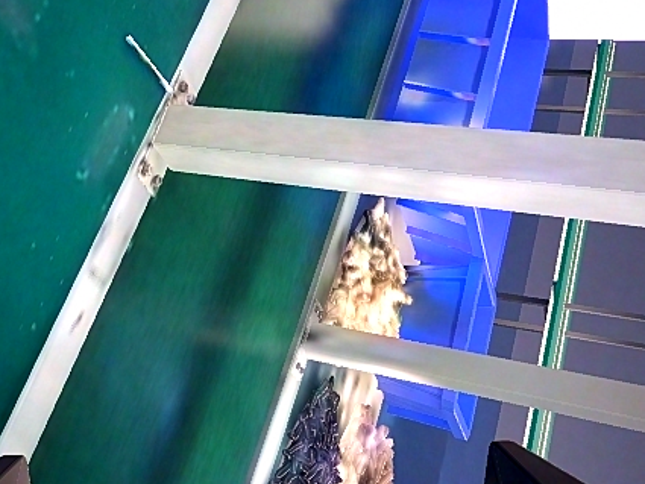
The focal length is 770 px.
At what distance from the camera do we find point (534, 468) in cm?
8.7

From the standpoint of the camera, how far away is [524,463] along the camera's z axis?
0.09 metres

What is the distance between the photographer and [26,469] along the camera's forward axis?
0.317ft

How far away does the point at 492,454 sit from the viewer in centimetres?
9.8
